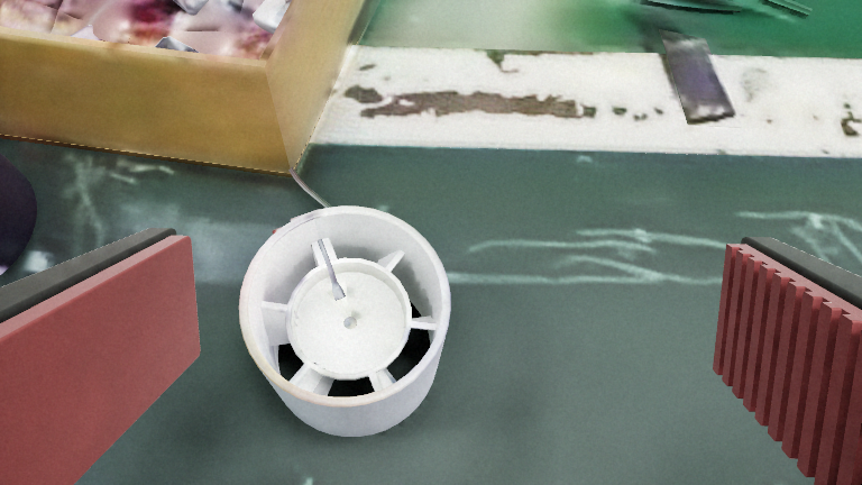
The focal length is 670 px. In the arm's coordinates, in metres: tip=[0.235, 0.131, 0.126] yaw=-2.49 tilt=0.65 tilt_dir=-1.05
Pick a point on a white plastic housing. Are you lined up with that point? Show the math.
White plastic housing: at (306, 281)
Spot straight below the gripper: (434, 349)
Error right in the image ≈ -0.037 m
Error up in the image ≈ 0.022 m
Image right, in the arm's axes = (cos(yaw), sin(yaw)) = (cos(-2.49), sin(-2.49)) = (-0.795, -0.606)
Image up, in the arm's axes = (-sin(yaw), cos(yaw)) = (0.606, -0.795)
Move = error right × image right + error up × image up = -0.037 × (-0.795, -0.606) + 0.022 × (0.606, -0.795) = (0.043, 0.005) m
Target = tip + move = (0.235, 0.131) + (0.043, 0.005) = (0.278, 0.136) m
Distance to move = √(0.043² + 0.005²) = 0.043 m
Lined up (within 0.02 m)? 0.043 ≥ 0.02, so no
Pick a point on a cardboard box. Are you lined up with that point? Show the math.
Cardboard box: at (94, 82)
Spot straight below the gripper: (434, 349)
Error right in the image ≈ -0.112 m
Error up in the image ≈ 0.086 m
Image right, in the arm's axes = (cos(yaw), sin(yaw)) = (cos(-2.49), sin(-2.49)) = (-0.795, -0.606)
Image up, in the arm's axes = (-sin(yaw), cos(yaw)) = (0.606, -0.795)
Move = error right × image right + error up × image up = -0.112 × (-0.795, -0.606) + 0.086 × (0.606, -0.795) = (0.141, 0.000) m
Target = tip + move = (0.235, 0.131) + (0.141, 0.000) = (0.376, 0.131) m
Distance to move = √(0.141² + 0.000²) = 0.141 m
Lined up (within 0.02 m)? 0.141 ≥ 0.02, so no
